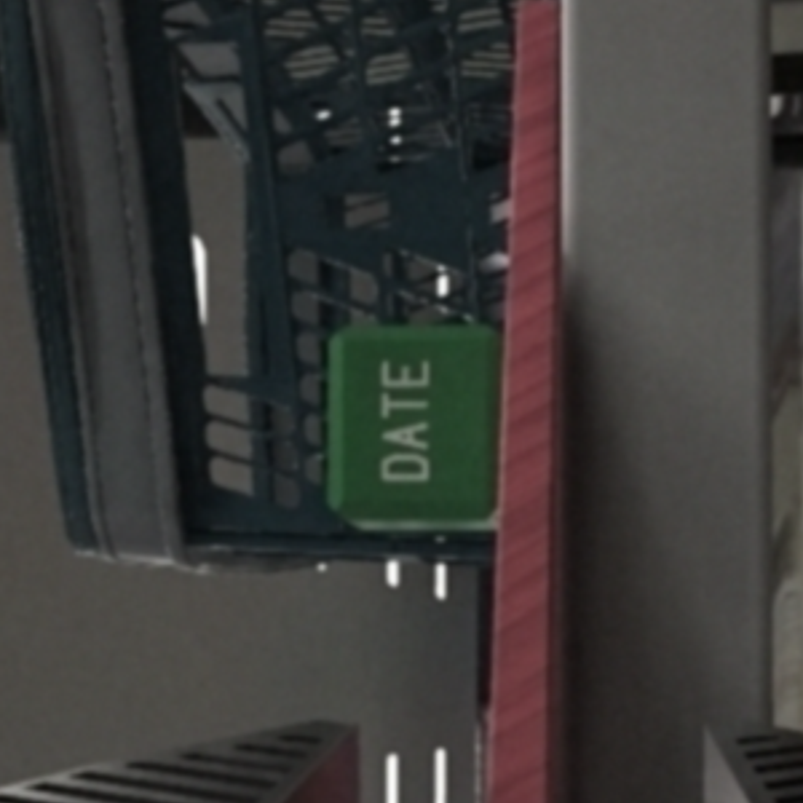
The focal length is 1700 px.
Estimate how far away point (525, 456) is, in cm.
16.0
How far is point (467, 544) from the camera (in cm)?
50.2
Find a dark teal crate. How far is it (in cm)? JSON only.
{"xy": [140, 279], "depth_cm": 49.7}
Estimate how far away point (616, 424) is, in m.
0.176
